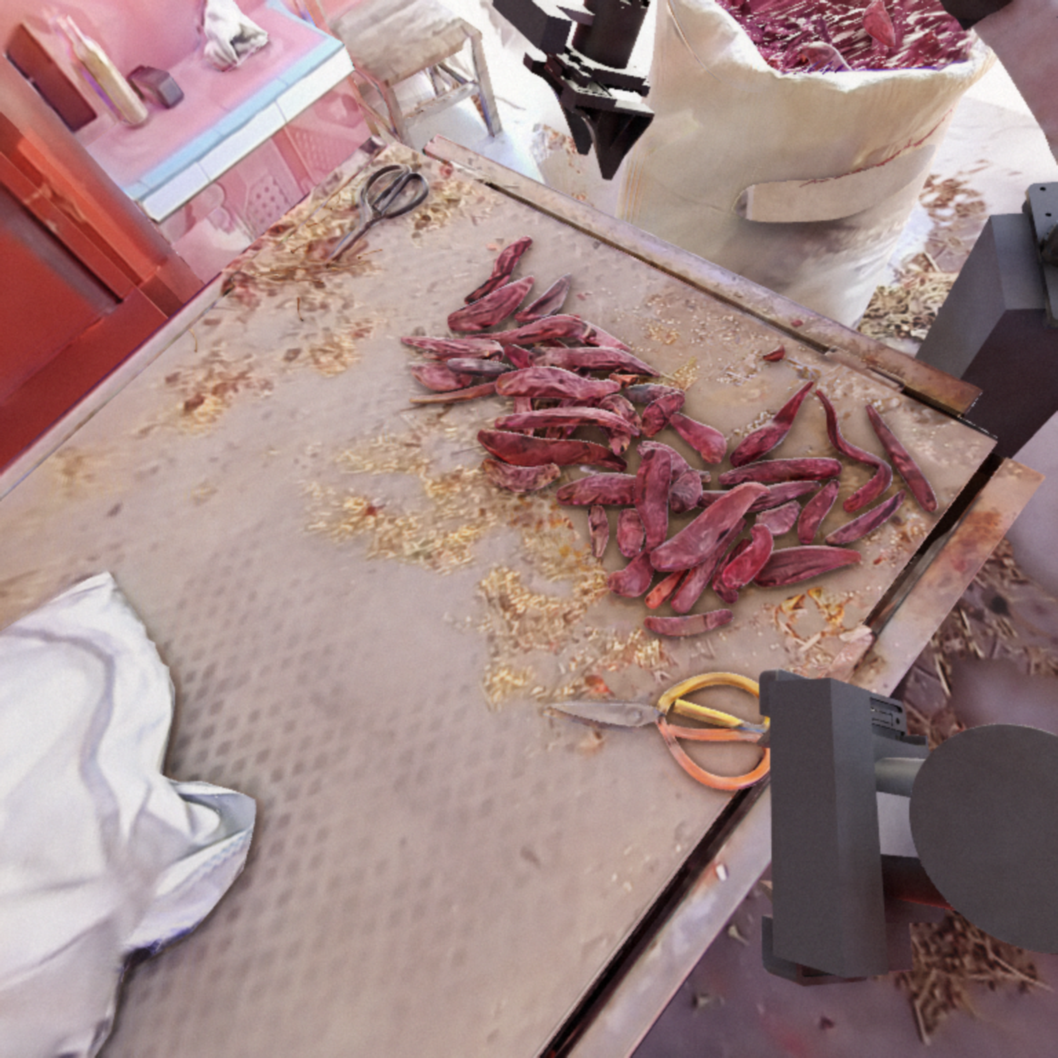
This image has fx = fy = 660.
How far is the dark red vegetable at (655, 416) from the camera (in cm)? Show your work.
Actual span: about 6.0 cm
Opposite edges: (642, 430), (679, 392)
Span in pixels = sqrt((679 - 642)^2 + (430 - 392)^2) = 53 px
Depth = focal length * actual span / span in pixels = 660 * 6.0 / 53 = 74.7 cm
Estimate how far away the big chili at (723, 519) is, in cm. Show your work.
Actual span: about 14.0 cm
Opposite edges: (658, 570), (766, 486)
Span in pixels = sqrt((766 - 658)^2 + (570 - 486)^2) = 137 px
Depth = focal length * actual span / span in pixels = 660 * 14.0 / 137 = 67.4 cm
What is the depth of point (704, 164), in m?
0.93
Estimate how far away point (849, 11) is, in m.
1.00
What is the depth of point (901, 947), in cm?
31.1
